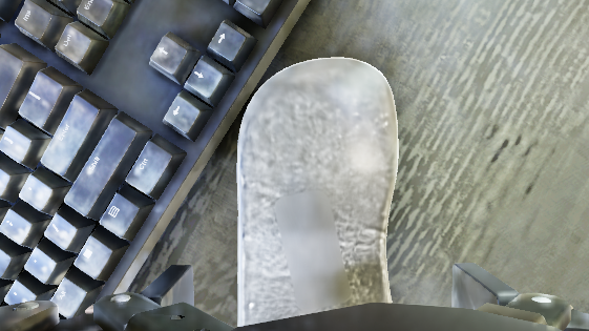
Q: how far away is the elongated rounded block @ (316, 255) from the camera in this shot
A: 19.6 centimetres
Q: Say how far the elongated rounded block @ (316, 255) is from the surface at (478, 109).
A: 11.2 centimetres
Q: Which is the far one, the surface at (329, 275) or the surface at (487, 228)?
A: the surface at (487, 228)
Q: Estimate the camera's range to the surface at (21, 330).
A: 9.4 centimetres
Q: If I'm looking through this camera, how far away is the surface at (188, 189)?
A: 24.3 centimetres
Q: Pick the nearer of the surface at (437, 165) and the surface at (47, 327).
A: the surface at (47, 327)
Q: If I'm looking through this camera, how far away is the surface at (478, 109)?
A: 23.4 centimetres
